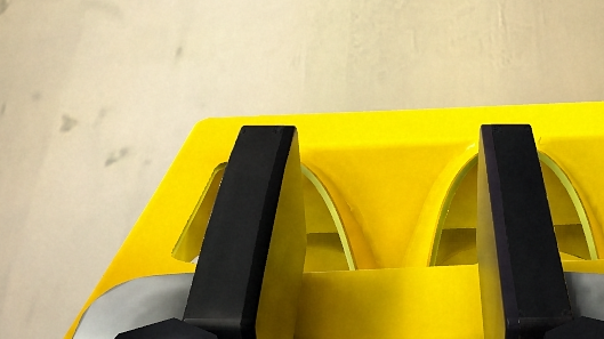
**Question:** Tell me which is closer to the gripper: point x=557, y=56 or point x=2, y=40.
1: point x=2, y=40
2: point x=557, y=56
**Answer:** 2

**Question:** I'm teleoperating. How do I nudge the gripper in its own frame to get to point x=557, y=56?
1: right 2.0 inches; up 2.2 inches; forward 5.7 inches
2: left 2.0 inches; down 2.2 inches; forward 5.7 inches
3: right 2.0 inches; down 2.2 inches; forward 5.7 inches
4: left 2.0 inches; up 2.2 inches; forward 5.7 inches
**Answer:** 3

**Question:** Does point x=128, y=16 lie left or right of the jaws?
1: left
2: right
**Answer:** 1

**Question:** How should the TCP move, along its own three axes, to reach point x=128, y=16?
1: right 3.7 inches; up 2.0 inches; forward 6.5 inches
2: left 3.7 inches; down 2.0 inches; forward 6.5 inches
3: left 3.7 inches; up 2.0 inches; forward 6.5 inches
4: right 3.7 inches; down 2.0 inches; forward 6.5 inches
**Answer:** 2

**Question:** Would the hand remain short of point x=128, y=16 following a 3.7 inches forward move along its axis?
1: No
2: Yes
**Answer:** 2

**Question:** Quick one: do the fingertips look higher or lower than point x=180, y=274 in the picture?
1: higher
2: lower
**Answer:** 1

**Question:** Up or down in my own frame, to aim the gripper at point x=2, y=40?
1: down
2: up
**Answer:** 1

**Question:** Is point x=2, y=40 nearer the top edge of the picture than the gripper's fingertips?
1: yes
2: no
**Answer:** 1

